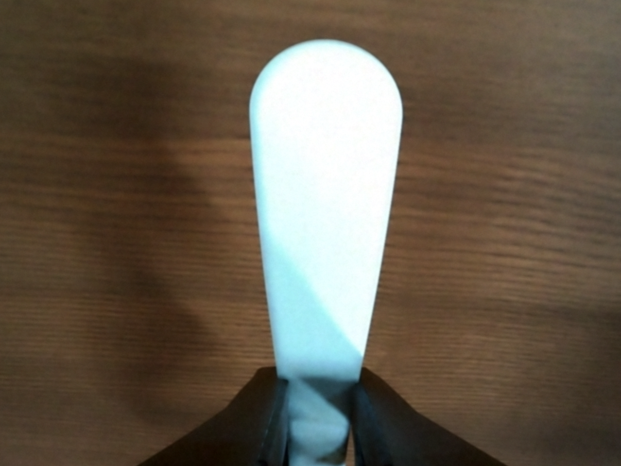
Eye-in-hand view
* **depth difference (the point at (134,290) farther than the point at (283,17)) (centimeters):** 5
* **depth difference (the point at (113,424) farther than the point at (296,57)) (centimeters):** 13
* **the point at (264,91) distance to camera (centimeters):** 11
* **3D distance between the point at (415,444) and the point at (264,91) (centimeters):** 5
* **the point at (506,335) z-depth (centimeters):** 21
